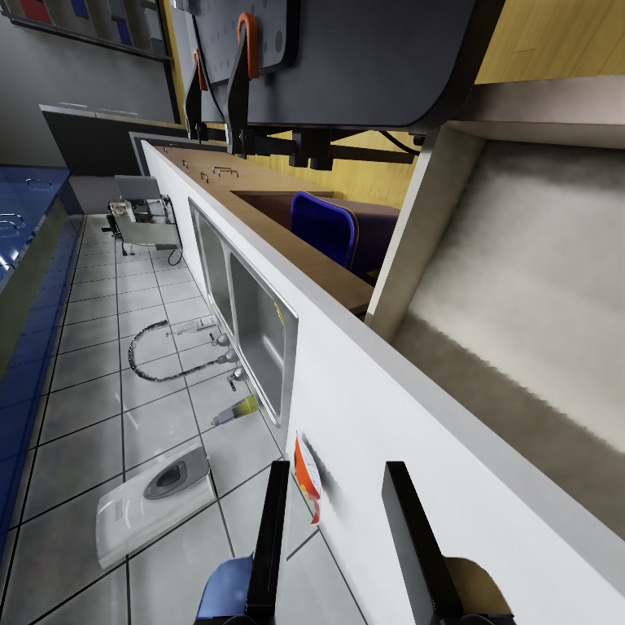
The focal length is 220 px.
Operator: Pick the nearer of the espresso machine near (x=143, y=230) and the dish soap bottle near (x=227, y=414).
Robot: dish soap bottle
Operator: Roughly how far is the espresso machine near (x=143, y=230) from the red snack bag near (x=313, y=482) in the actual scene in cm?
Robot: 158.4
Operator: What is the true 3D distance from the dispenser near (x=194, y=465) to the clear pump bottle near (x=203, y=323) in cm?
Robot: 58.9
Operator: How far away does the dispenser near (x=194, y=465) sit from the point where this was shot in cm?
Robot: 57.8
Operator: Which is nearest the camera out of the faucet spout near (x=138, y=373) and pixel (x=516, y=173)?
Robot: pixel (x=516, y=173)
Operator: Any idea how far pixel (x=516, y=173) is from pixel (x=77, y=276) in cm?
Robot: 197.5
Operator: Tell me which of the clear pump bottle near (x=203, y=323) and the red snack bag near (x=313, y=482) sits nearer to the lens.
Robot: red snack bag
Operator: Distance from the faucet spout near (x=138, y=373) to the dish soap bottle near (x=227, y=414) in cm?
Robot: 33.6
